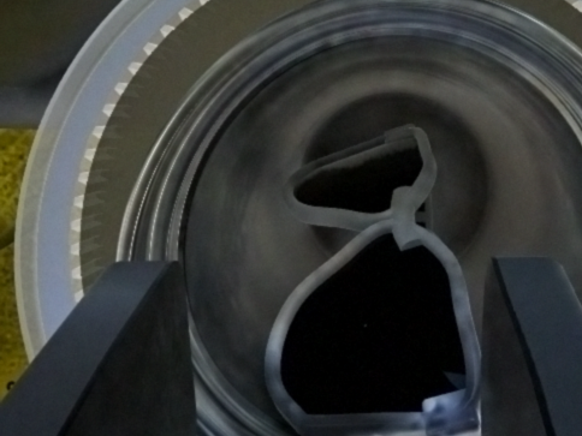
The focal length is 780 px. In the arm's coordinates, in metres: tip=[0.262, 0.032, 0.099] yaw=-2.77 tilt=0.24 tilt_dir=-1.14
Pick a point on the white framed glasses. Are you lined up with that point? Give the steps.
White framed glasses: pixel (381, 272)
Spot straight below the gripper: (373, 192)
Offset right in the image ≈ 0.003 m
Offset up in the image ≈ -0.014 m
Image right, in the arm's axes = (cos(yaw), sin(yaw)) = (cos(-2.77), sin(-2.77)) = (-0.932, -0.363)
Image up, in the arm's axes = (-sin(yaw), cos(yaw)) = (0.363, -0.932)
Move = offset right × image right + offset up × image up = 0.003 × (-0.932, -0.363) + (-0.014) × (0.363, -0.932) = (-0.008, 0.012) m
New position = tip + move = (0.262, 0.032) + (-0.008, 0.012) = (0.254, 0.044) m
Length of the move = √((-0.008)² + 0.012²) = 0.014 m
Lined up (within 0.02 m)? 0.014 < 0.02, so yes
